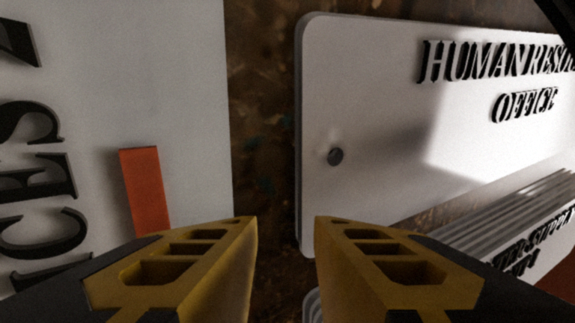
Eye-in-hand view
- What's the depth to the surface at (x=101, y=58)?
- About 3.2 inches.
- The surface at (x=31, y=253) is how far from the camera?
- About 3.4 inches.
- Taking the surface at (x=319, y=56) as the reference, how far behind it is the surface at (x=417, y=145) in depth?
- About 2.2 inches.
